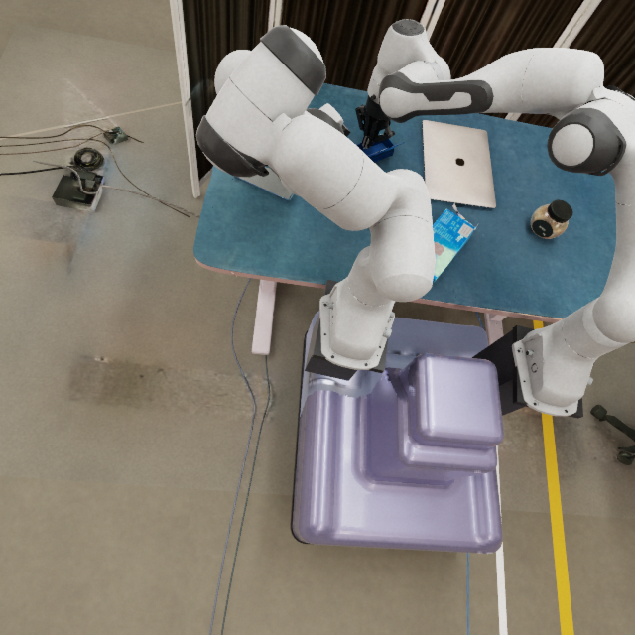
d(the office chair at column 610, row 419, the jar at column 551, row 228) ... 1.03 meters
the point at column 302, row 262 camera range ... 1.18 meters
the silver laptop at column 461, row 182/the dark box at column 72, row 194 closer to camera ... the silver laptop
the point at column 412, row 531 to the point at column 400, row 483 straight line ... 0.13 meters
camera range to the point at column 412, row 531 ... 1.31 meters
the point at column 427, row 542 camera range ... 1.31 meters
